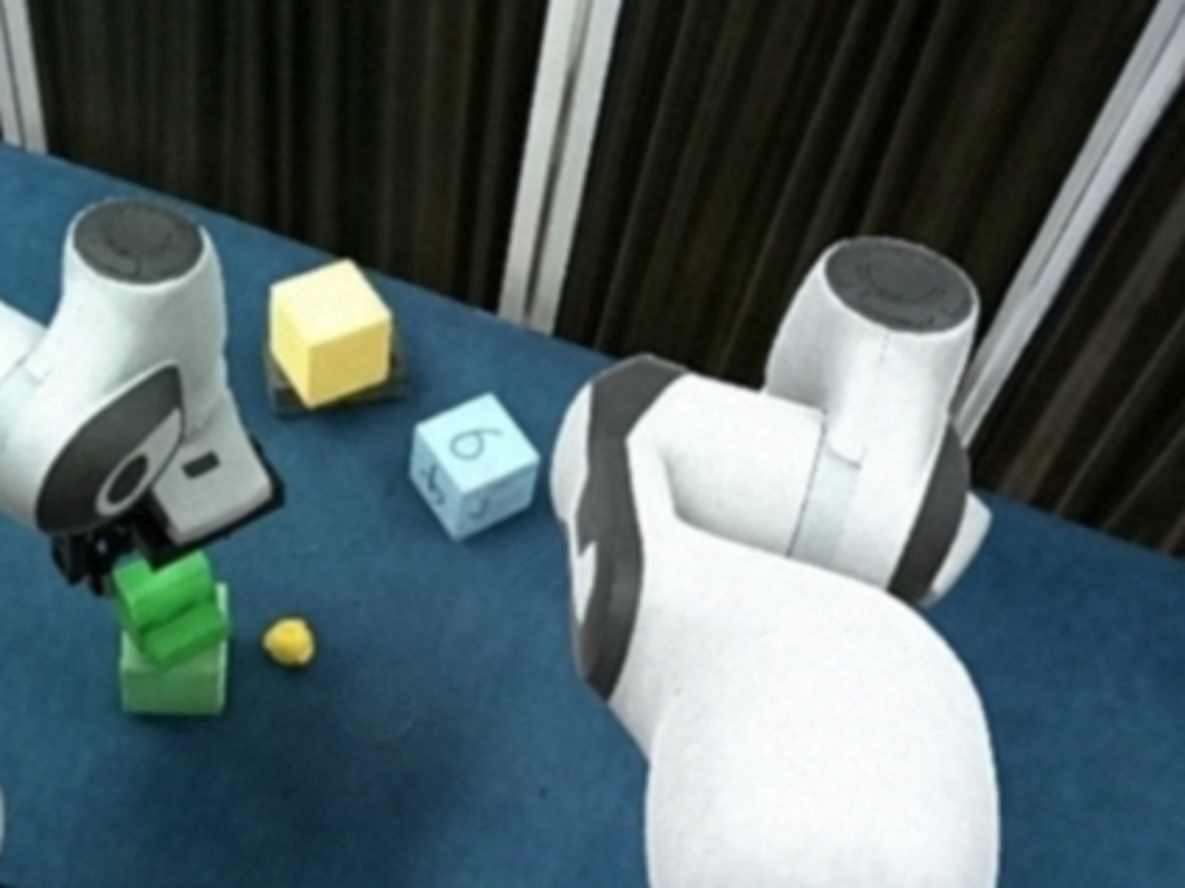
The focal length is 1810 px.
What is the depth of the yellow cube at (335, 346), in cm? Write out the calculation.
Actual size ≈ 10.3 cm
Endpoints: (308, 274), (352, 390)
Size in pixels = sqrt((352 - 308)^2 + (390 - 274)^2) = 124 px
Depth = focal length * actual size / size in pixels = 1810 * 10.3 / 124 = 150.3 cm
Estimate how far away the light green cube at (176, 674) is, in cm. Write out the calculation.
Actual size ≈ 7.1 cm
Endpoints: (120, 671), (223, 678)
Size in pixels = sqrt((223 - 120)^2 + (678 - 671)^2) = 103 px
Depth = focal length * actual size / size in pixels = 1810 * 7.1 / 103 = 124.8 cm
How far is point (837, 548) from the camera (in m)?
0.79
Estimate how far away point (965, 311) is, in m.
0.82
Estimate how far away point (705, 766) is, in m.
0.53
